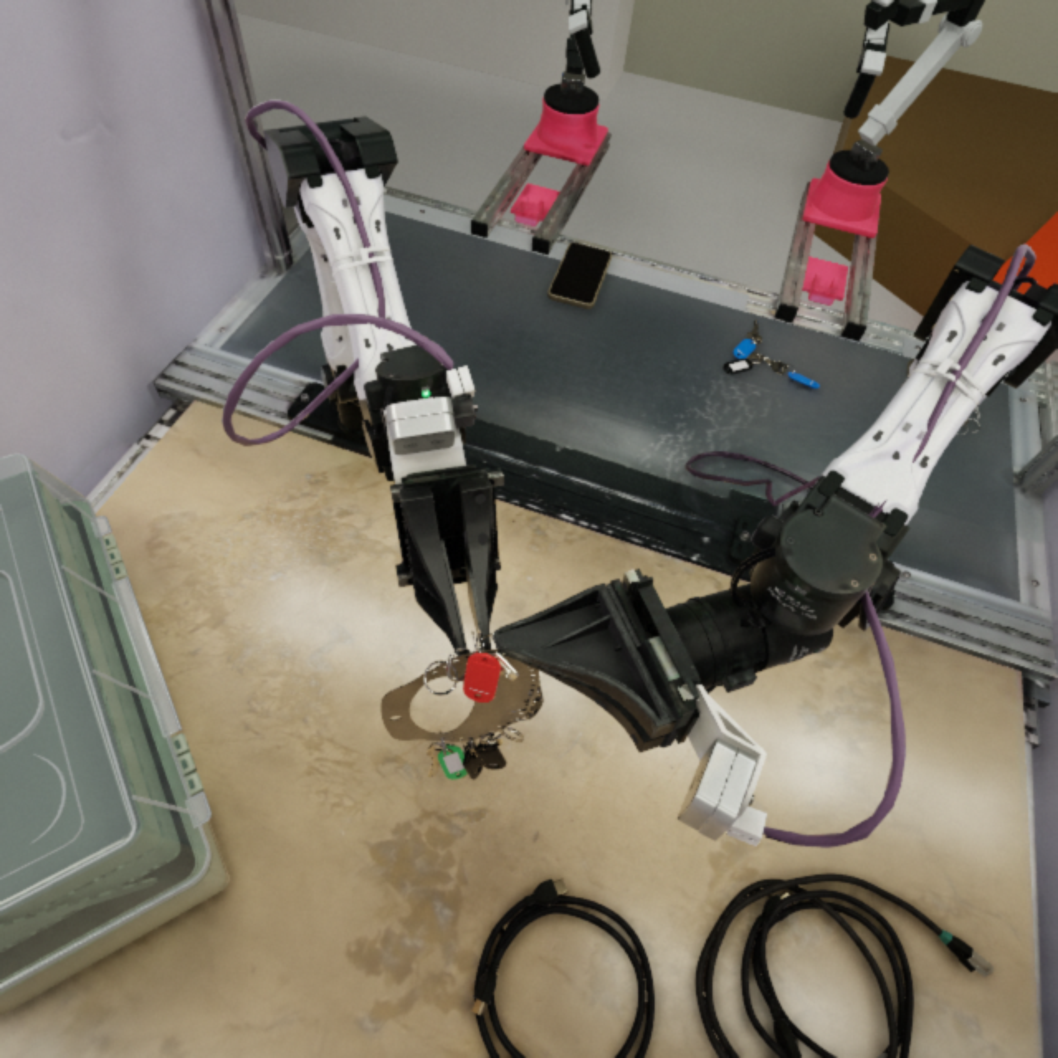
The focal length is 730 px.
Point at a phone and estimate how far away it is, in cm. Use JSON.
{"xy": [592, 262], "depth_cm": 120.6}
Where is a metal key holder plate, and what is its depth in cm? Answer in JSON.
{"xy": [486, 721], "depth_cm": 60.0}
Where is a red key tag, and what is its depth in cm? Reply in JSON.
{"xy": [488, 678], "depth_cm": 47.6}
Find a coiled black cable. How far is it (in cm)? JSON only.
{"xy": [964, 951], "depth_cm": 66.1}
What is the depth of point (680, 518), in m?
0.94
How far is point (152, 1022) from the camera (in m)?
0.60
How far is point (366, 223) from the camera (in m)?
0.60
